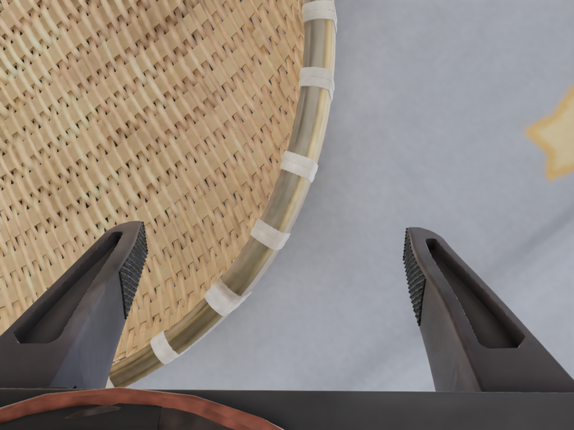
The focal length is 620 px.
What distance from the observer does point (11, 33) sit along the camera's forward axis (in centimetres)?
31.5

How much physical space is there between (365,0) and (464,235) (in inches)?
4.34

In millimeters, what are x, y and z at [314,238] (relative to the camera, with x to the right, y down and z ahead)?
(12, 11, 278)

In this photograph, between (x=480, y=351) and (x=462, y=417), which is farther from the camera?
(x=480, y=351)

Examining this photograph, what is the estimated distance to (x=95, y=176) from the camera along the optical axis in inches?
11.87

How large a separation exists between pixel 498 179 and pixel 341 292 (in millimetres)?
82

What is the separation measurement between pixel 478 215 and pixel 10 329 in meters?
0.194

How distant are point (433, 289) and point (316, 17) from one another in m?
0.102

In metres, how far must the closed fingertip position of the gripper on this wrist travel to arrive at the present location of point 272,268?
0.121

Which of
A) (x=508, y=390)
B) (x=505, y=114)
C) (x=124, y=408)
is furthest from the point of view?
(x=505, y=114)

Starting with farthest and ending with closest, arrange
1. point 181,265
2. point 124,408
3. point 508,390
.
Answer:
point 181,265 → point 508,390 → point 124,408

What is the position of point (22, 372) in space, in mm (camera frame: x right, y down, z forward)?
(-45, 27, 105)

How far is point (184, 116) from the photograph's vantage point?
0.287 meters

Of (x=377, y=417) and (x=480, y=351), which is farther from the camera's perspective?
(x=480, y=351)

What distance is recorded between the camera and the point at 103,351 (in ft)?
0.430

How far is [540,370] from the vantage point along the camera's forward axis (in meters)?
0.105

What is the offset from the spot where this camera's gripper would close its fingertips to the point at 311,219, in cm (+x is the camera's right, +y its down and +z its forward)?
(1.4, -0.6, 11.4)

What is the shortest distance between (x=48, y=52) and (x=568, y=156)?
24.4cm

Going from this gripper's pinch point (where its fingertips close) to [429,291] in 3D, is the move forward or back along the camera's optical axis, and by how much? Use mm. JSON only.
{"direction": "back", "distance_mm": 27}

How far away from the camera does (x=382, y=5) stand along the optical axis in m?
0.268

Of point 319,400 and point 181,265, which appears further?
point 181,265

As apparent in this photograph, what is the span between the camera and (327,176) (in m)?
0.276

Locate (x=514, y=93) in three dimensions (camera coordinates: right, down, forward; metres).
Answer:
(0.093, -0.049, 0.253)

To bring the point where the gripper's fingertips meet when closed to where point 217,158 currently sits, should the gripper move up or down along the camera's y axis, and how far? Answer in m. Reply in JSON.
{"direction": "up", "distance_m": 0.033}

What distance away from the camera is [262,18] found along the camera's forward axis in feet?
0.859

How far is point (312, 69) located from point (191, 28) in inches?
4.32

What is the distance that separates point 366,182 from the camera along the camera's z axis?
10.67 inches
